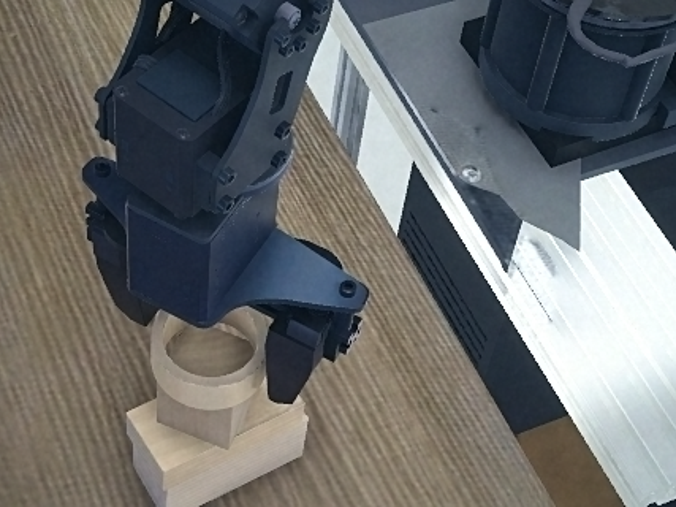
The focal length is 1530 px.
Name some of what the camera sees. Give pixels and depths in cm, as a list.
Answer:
- flat wooden block (165, 457): 55.3 cm

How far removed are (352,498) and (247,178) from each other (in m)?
0.213

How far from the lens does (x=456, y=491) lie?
60.8cm

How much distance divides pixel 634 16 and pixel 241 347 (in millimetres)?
220

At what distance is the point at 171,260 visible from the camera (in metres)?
0.449

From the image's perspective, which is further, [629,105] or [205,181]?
[629,105]

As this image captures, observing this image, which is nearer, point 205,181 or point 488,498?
point 205,181

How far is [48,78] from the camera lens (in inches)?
28.26

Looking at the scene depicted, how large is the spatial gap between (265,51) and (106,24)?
366mm

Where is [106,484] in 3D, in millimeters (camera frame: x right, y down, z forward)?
(-90, 90, 595)

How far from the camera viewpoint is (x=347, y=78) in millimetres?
1130

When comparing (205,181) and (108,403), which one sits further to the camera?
(108,403)

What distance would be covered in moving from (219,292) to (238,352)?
0.084 meters

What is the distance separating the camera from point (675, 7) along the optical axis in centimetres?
63.5

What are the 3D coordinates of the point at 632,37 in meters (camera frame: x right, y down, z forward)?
(0.126, -0.092, 0.651)

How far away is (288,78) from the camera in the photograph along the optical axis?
414 mm

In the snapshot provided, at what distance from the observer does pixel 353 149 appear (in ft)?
3.938

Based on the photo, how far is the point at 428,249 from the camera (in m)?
1.188
